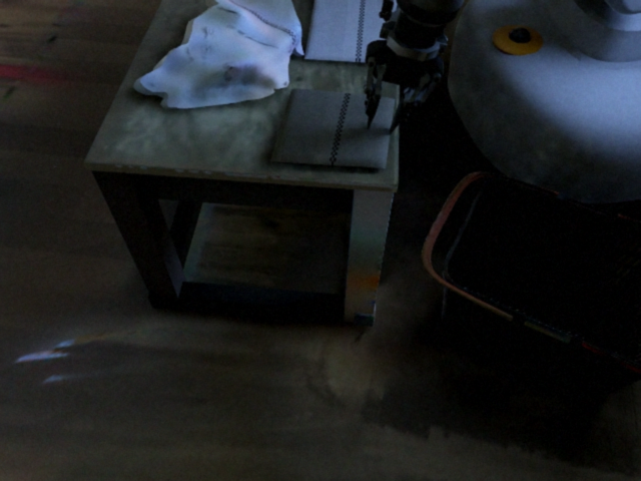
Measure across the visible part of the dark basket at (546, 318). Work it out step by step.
Physical span ≈ 29.6 cm
Edges: (514, 362), (572, 198)
Span in the image = √((572 − 514)² + (362 − 198)²) = 174 px
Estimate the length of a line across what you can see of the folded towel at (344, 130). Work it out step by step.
Physical span ≈ 14.4 cm
Edges: (281, 124), (389, 135)
Span in the image = √((389 − 281)² + (135 − 124)²) = 109 px
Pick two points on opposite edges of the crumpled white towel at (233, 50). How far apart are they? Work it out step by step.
Physical span ≈ 20.3 cm
Edges: (162, 58), (301, 43)
Span in the image = √((301 − 162)² + (58 − 43)²) = 140 px
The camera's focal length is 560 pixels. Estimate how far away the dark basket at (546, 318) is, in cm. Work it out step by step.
Distance from the camera = focal length × physical span ÷ span in the image = 560 × 29.6 ÷ 174 = 95.3 cm
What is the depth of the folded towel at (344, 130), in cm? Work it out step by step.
Distance from the camera = focal length × physical span ÷ span in the image = 560 × 14.4 ÷ 109 = 74.0 cm
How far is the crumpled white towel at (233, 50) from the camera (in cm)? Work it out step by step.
Distance from the camera = focal length × physical span ÷ span in the image = 560 × 20.3 ÷ 140 = 81.2 cm
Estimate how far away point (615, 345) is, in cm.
97.8
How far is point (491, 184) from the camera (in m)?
0.984
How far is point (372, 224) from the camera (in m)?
0.773
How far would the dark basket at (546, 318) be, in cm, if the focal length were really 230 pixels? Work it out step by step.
Distance from the camera = focal length × physical span ÷ span in the image = 230 × 29.6 ÷ 174 = 39.1 cm
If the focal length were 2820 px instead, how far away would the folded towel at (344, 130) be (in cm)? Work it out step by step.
Distance from the camera = focal length × physical span ÷ span in the image = 2820 × 14.4 ÷ 109 = 372.6 cm
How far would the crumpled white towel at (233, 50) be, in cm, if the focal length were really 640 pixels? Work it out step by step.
Distance from the camera = focal length × physical span ÷ span in the image = 640 × 20.3 ÷ 140 = 92.8 cm
